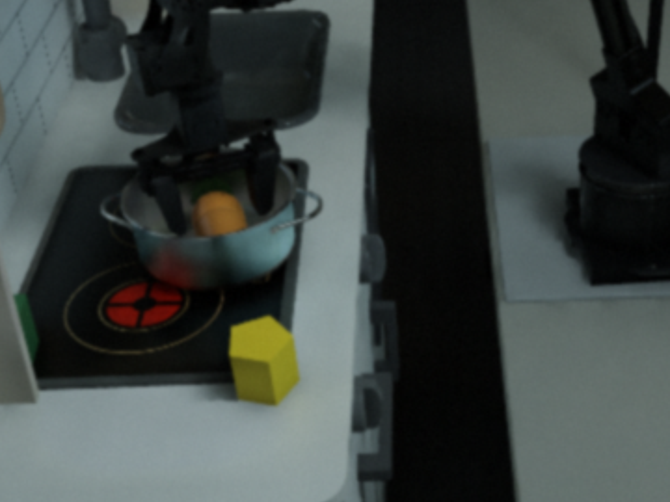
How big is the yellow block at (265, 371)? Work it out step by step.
True span ≈ 5.3 cm
Edge pixels: (257, 320), (271, 405)
Span in the image = sqrt((271 - 257)^2 + (405 - 320)^2) = 86 px
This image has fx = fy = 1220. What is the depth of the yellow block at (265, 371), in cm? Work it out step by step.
Distance = focal length * true span / span in the image = 1220 * 5.3 / 86 = 75.2 cm
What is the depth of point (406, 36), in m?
2.50
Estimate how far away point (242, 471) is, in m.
0.71
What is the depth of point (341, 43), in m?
1.17
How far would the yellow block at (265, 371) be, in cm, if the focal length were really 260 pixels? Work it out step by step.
Distance = focal length * true span / span in the image = 260 * 5.3 / 86 = 16.0 cm
